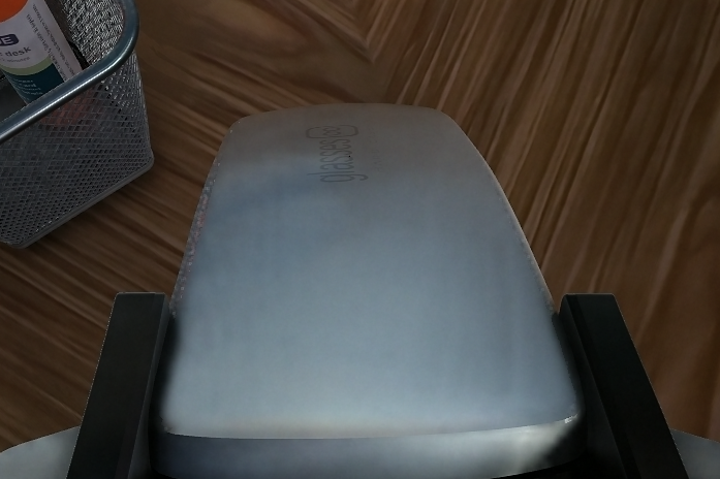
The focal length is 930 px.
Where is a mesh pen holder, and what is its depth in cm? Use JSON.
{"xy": [16, 171], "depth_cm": 29.5}
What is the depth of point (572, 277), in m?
0.36
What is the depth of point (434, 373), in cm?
11.4
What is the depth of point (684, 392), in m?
0.35
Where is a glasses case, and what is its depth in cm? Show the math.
Location: (367, 294)
Edges: (167, 327), (564, 327)
Apparent span = 564 - 167 = 397 px
Real span: about 5.3 cm
Depth = focal length * real span / apparent span = 930 * 5.3 / 397 = 12.4 cm
